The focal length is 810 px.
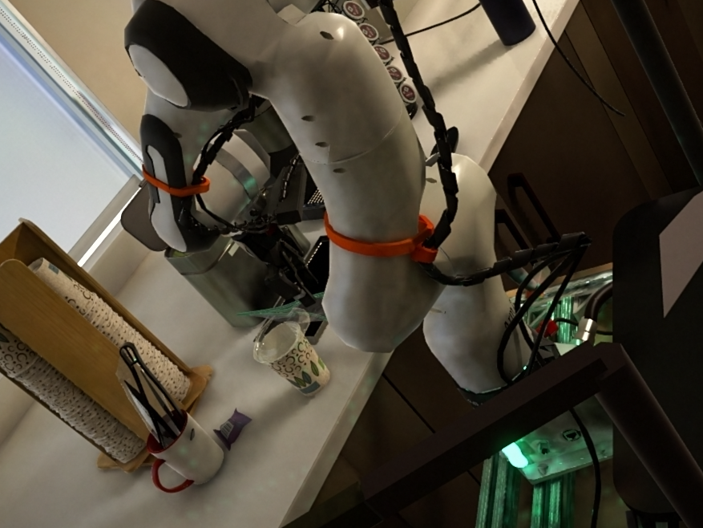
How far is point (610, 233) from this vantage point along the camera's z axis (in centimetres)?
200.6

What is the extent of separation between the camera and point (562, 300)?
120.4 cm

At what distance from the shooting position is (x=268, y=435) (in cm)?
139.0

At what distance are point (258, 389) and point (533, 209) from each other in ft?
2.358

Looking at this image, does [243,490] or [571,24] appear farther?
[571,24]

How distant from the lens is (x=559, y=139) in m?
1.852

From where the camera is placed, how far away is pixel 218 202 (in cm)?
105.0

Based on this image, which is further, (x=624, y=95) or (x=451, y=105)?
(x=624, y=95)

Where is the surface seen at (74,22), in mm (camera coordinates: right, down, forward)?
(-728, -635, 2126)

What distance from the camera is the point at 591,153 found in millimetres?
1954

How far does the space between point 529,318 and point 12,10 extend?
1553mm

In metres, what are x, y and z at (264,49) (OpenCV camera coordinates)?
(-0.074, -0.183, 0.691)

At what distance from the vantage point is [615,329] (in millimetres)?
914

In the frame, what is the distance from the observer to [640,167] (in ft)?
7.023

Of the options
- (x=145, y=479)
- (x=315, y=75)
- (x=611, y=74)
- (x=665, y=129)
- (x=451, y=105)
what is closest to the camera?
(x=315, y=75)

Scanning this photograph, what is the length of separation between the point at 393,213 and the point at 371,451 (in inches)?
27.55

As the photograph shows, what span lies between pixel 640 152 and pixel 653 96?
0.190 metres
